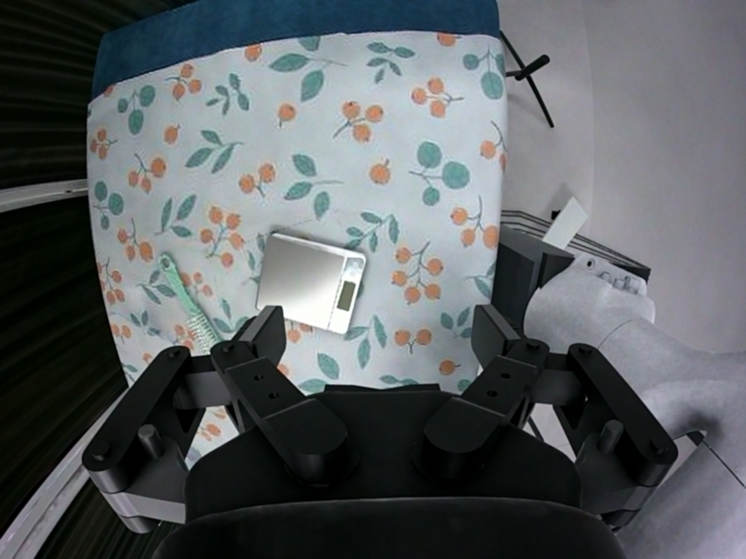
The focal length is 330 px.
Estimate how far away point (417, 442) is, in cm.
6.3
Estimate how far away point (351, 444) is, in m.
0.06
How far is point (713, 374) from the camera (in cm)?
14.5
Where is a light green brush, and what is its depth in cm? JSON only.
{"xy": [178, 286], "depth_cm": 41.2}
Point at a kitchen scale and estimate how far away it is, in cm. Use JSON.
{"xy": [326, 283], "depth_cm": 39.4}
